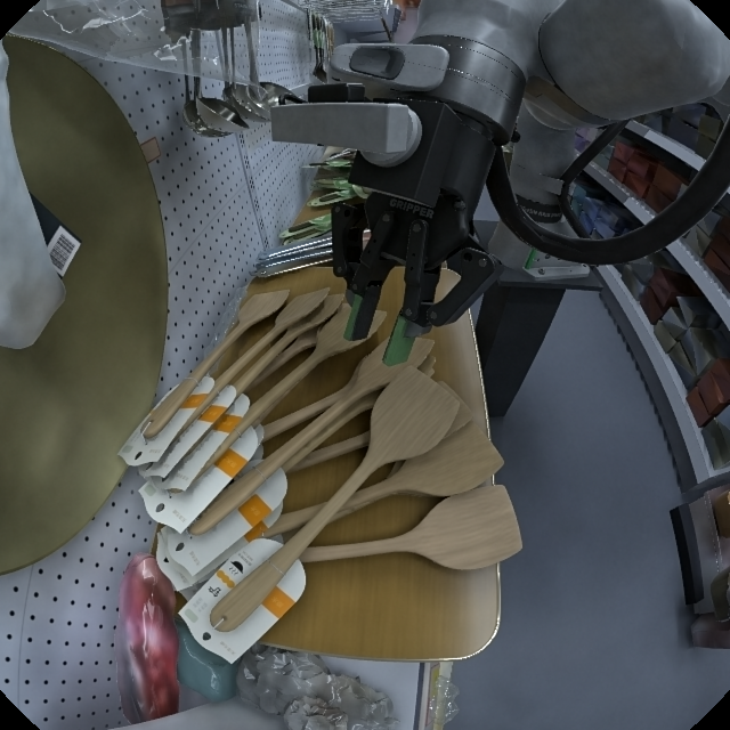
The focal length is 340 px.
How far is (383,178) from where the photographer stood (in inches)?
6.72

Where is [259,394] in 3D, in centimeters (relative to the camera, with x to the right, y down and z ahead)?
(-14.4, 4.0, 44.2)

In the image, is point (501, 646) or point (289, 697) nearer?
point (289, 697)

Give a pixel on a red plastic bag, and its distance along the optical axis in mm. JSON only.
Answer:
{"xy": [151, 613], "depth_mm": 226}

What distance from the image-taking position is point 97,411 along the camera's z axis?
10.04 inches

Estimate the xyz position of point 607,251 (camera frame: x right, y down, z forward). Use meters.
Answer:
(0.174, -0.082, 0.189)

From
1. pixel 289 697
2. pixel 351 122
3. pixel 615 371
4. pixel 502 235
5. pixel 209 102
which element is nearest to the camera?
pixel 351 122

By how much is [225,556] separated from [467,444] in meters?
0.280

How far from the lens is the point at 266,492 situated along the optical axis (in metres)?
0.302

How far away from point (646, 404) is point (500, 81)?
4.639 ft

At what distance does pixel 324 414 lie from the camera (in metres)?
0.360

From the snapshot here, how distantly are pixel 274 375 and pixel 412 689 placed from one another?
0.470 meters

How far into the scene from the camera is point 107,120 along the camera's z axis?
202 mm

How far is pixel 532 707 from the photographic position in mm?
471

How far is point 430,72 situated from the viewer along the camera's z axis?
0.138 meters

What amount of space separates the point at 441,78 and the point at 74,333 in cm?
34.5

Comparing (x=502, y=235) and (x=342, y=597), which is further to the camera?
(x=502, y=235)

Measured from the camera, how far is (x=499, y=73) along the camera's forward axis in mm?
134

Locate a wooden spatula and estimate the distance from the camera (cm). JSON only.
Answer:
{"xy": [408, 427], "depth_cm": 35.5}
